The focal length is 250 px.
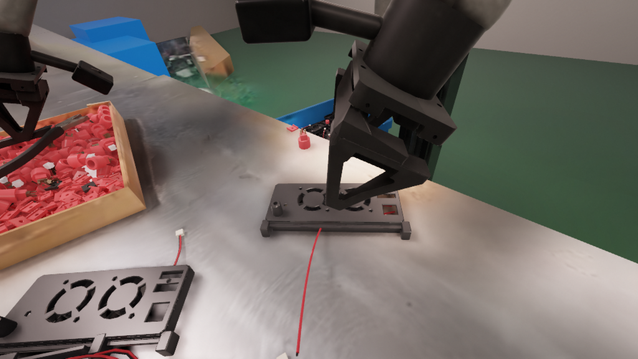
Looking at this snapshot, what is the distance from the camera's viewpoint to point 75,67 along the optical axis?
0.356 metres

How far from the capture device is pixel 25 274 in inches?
9.65

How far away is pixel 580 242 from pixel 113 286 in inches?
16.01

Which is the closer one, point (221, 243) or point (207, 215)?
point (221, 243)

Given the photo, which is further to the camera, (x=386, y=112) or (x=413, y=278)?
(x=386, y=112)

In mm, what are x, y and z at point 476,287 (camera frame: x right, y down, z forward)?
(126, 86, 203)

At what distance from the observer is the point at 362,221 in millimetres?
243

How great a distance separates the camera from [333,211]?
0.836 feet

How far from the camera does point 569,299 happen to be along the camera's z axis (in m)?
0.191

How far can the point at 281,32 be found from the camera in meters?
0.147

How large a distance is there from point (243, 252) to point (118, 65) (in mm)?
899

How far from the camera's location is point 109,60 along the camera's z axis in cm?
86.4

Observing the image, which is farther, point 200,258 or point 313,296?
point 200,258

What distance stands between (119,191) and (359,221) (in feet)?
0.852

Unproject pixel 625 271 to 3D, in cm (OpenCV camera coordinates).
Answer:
(24.6, 7.4, 20.3)

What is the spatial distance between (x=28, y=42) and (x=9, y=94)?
70mm

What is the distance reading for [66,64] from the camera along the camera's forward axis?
0.350 meters
